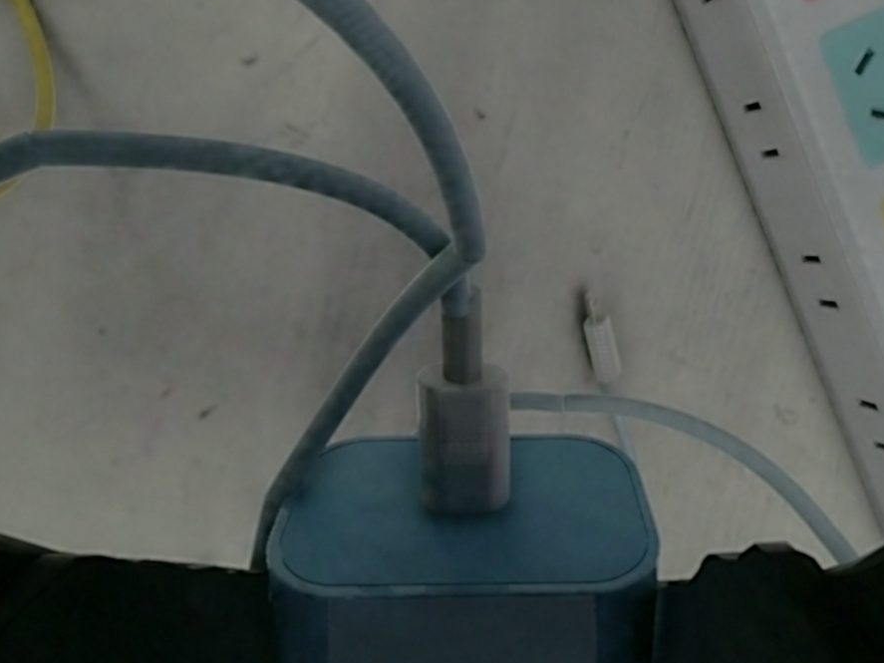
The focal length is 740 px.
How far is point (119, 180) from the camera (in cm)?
16.4
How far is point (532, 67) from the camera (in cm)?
18.9
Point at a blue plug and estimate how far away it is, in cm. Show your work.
Pixel: (401, 604)
Edge pixels: (269, 572), (658, 572)
Apparent size = 658 - 269 = 389 px
True size ≈ 4.0 cm
Depth = focal length * true size / apparent size = 740 * 4.0 / 389 = 7.6 cm
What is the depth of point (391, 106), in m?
0.180
